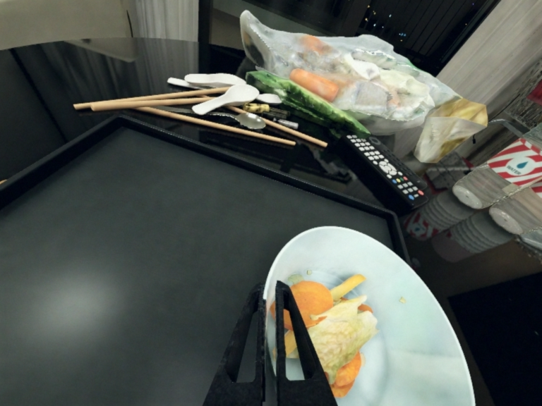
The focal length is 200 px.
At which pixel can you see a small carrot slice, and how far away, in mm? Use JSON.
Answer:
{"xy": [343, 372], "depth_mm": 115}

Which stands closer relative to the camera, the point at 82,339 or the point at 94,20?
the point at 82,339

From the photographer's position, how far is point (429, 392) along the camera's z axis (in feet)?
0.358

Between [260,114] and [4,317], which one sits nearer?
[4,317]

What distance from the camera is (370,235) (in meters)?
0.233

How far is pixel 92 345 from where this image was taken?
0.378ft

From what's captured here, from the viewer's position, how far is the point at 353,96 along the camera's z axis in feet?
1.138

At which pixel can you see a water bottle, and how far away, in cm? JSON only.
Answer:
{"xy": [491, 188], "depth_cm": 31.5}

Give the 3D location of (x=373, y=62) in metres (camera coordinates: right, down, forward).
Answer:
(0.213, -0.291, 0.411)

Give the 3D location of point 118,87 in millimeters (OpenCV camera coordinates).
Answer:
(-218, -166, 284)

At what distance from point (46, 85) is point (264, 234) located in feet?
1.073

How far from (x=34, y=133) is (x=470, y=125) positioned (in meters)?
0.628

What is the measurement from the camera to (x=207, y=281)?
0.153 meters

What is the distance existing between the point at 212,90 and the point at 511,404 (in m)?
0.491

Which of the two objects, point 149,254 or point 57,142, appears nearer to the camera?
point 149,254

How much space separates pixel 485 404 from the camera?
0.527 ft

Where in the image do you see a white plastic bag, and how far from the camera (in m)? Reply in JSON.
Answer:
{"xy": [403, 98], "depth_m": 0.351}

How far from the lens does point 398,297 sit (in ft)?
0.468

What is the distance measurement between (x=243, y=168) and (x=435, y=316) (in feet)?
0.697

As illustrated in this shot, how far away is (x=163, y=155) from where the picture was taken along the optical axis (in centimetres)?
22.0

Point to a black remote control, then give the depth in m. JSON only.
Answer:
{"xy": [396, 181], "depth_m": 0.302}
